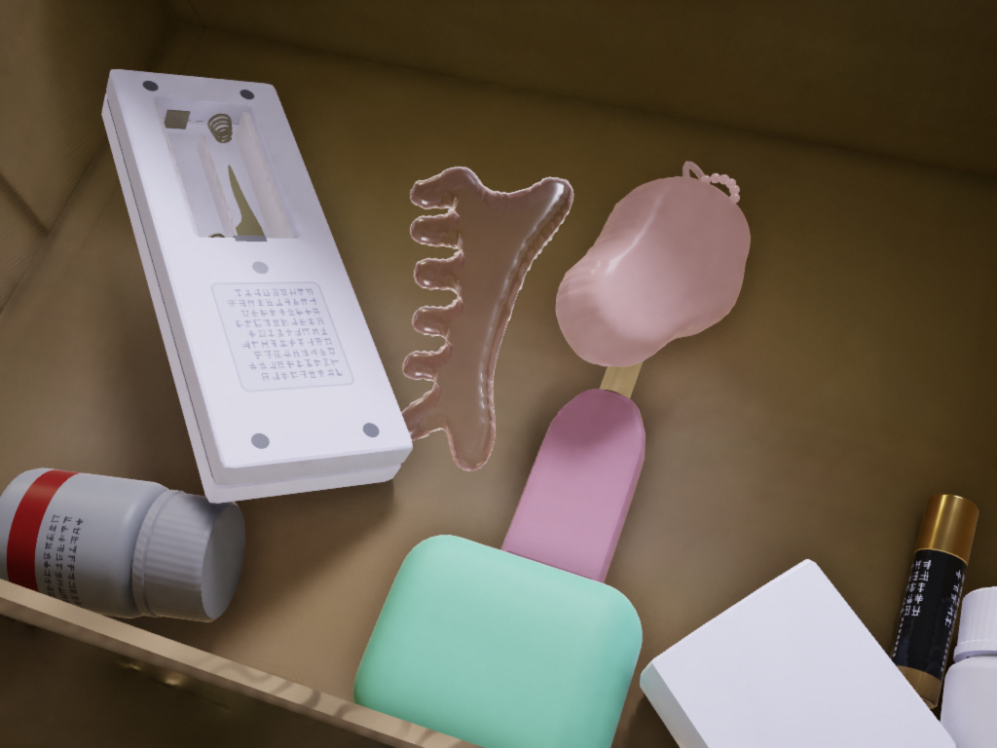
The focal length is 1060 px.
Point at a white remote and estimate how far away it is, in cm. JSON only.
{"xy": [243, 369], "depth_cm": 23.2}
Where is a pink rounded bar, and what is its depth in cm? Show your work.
Pixel: (575, 539)
Edge pixels: (533, 463), (632, 496)
Size in the image = √((632 − 533)² + (496 − 463)²) = 104 px
True size ≈ 2.3 cm
Depth = focal length × true size ÷ size in the image = 1060 × 2.3 ÷ 104 = 23.4 cm
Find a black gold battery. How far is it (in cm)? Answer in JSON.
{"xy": [919, 643], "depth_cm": 21.0}
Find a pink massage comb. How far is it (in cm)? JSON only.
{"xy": [456, 370], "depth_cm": 25.2}
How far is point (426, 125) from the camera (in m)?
0.299
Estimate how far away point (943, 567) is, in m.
0.216
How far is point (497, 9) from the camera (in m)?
0.276
